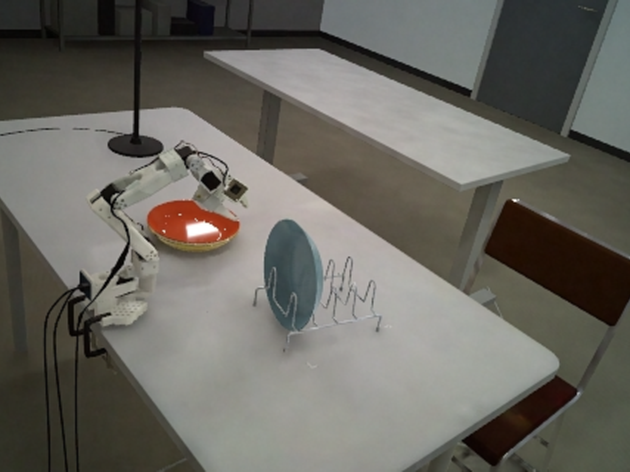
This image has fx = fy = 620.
If I'm looking through this camera, how far away is the spot at [6, 406]?
Answer:
5.9 feet.
Camera distance of the brown chair at [611, 275]?
Answer:
4.9 feet.
Range to the spot at [191, 195]?
Answer:
5.1 feet.
Am I right that the spot at [419, 306] is closer to the camera than the spot at [520, 295], or not? Reply YES or NO.
Answer:
YES.
Depth comparison between the spot at [334, 252] and the spot at [620, 427]: which is farther?
Answer:
The spot at [620, 427].
Tell me if the spot at [233, 158] is nearer to the camera than 3 feet. Reply YES or NO.
Answer:
NO.
